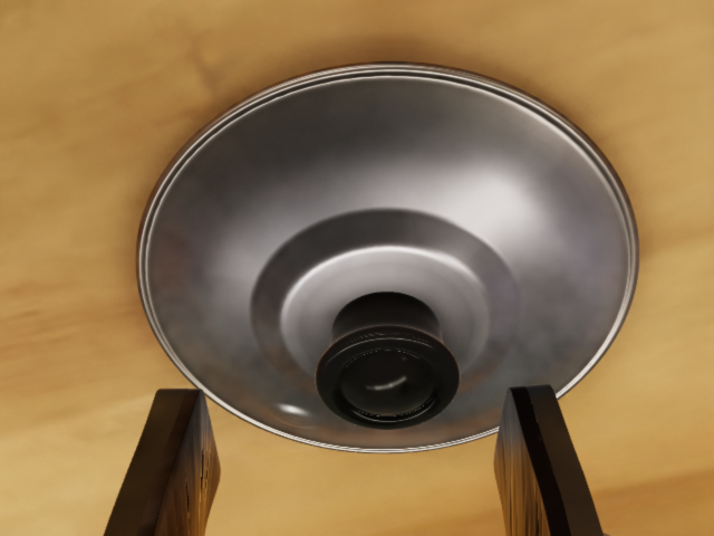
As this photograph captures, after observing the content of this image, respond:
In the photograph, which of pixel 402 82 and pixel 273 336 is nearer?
pixel 402 82

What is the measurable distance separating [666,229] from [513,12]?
0.053 m

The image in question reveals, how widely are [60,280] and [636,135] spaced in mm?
114

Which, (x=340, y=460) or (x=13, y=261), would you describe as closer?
(x=13, y=261)

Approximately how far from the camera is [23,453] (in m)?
0.172

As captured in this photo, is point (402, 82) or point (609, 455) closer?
point (402, 82)

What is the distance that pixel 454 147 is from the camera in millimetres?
104

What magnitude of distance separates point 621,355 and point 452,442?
1.71 inches

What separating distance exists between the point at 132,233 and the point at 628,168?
0.094 metres

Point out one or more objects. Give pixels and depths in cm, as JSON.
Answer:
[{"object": "silver lid", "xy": [372, 265], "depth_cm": 11.2}]

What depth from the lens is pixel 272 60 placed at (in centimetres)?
10.6

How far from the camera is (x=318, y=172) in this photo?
0.106 meters

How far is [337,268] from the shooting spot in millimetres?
113

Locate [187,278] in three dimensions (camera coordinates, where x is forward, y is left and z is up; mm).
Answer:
(122, 31, -2)

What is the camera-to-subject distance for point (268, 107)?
103 millimetres

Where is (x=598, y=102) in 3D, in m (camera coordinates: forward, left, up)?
(0.110, -0.040, 0.028)

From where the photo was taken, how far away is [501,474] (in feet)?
0.355

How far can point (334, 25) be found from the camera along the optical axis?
0.102m
